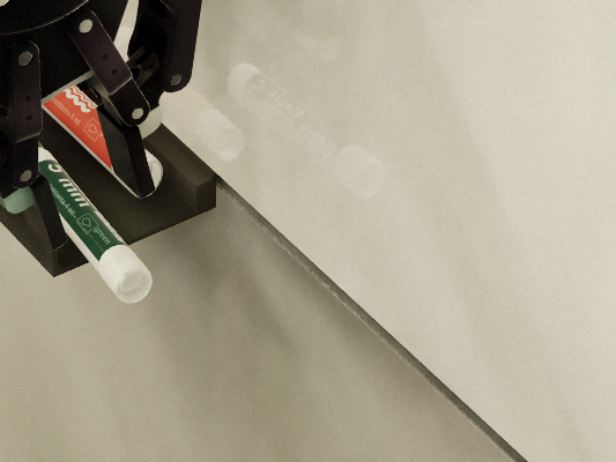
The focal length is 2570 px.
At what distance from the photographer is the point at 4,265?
1320 millimetres

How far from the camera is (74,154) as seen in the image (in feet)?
3.644

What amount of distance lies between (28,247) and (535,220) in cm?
27.1

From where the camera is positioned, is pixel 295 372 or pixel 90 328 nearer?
pixel 295 372

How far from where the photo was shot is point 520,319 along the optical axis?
907 mm

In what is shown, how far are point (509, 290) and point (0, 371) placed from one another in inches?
21.03

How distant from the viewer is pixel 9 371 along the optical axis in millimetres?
1370

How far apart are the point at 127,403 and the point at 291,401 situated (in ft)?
0.574

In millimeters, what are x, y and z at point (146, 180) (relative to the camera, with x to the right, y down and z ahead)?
(-64, -20, 1009)

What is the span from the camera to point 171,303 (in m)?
1.161

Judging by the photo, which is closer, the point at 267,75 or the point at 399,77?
the point at 399,77

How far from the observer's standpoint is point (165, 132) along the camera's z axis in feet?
3.597

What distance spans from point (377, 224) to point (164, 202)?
0.144 metres

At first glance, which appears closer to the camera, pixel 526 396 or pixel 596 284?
pixel 596 284

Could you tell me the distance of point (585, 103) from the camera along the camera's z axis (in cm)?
82.0

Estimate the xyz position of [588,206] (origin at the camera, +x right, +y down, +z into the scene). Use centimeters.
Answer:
(9.2, -0.8, 84.1)

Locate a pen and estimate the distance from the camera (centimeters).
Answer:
[73, 203], 105.3 centimeters

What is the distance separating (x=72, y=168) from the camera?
1.103 meters
